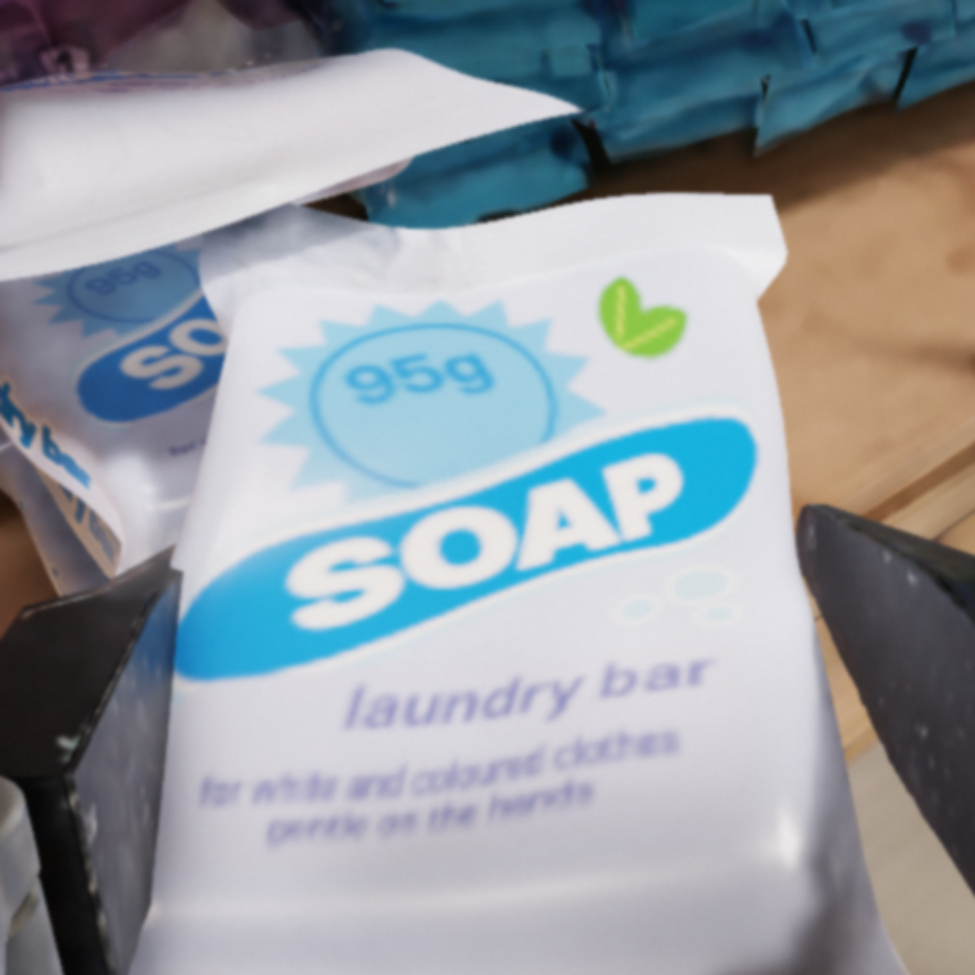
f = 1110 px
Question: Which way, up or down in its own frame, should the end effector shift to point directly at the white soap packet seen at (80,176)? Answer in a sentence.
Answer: For pointing at the white soap packet seen at (80,176), the required vertical shift in the tool frame is up.

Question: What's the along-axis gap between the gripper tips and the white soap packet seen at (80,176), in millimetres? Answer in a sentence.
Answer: Moving straight along its axis, the tool tip reaches the level of the white soap packet seen at (80,176) after 35 mm.

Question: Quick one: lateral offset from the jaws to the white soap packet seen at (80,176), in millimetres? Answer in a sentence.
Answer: Measured left/right from the fingertips, the white soap packet seen at (80,176) sits 57 mm to the left.

